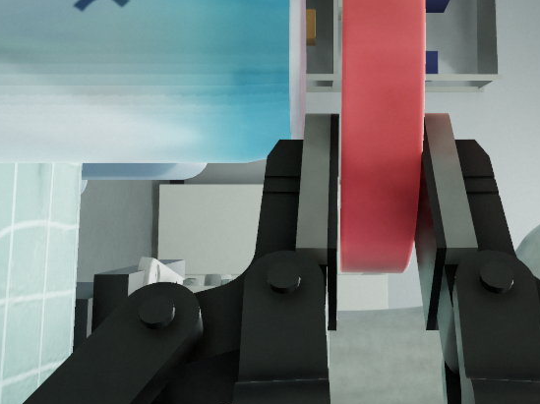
In terms of depth, which comes first from the camera: the spot at pixel <438, 321> or the spot at pixel <90, 26>? Answer: The spot at pixel <438, 321>, I think.
How far off is the spot at pixel <517, 277> from whoever took this picture? Answer: Its depth is about 11.1cm.
For my depth test, please say which of the spot at pixel <130, 20> and the spot at pixel <382, 47> is the farther object. Answer: My answer is the spot at pixel <130, 20>.
Give me the direct distance from the spot at pixel <244, 377> to the spot at pixel <90, 26>. Answer: About 8.8cm apart.
